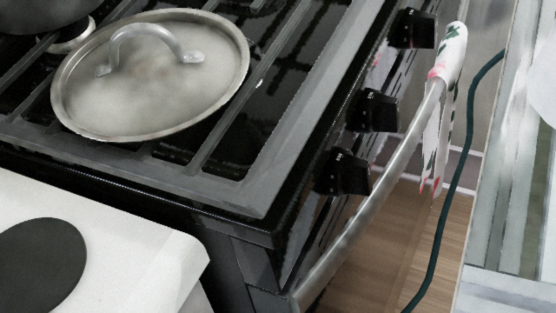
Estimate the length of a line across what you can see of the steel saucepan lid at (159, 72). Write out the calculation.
Actual size ≈ 19.4 cm
Endpoints: (53, 108), (247, 44)
Size in pixels = √((247 - 53)² + (108 - 44)²) = 204 px
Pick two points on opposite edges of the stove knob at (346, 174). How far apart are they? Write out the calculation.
Actual size ≈ 4.8 cm
Endpoints: (346, 148), (346, 194)
Size in pixels = 194 - 148 = 46 px
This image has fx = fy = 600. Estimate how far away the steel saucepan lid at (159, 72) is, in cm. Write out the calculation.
Distance = focal length × actual size / size in pixels = 600 × 19.4 / 204 = 57.1 cm
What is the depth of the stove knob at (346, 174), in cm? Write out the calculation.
Distance = focal length × actual size / size in pixels = 600 × 4.8 / 46 = 62.6 cm
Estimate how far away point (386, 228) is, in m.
0.991
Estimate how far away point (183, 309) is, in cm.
52.5
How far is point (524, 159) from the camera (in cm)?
49.4
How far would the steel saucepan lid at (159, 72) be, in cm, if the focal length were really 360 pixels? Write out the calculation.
Distance = focal length × actual size / size in pixels = 360 × 19.4 / 204 = 34.2 cm
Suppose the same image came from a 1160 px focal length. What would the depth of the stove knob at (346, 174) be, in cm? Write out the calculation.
Distance = focal length × actual size / size in pixels = 1160 × 4.8 / 46 = 121.0 cm
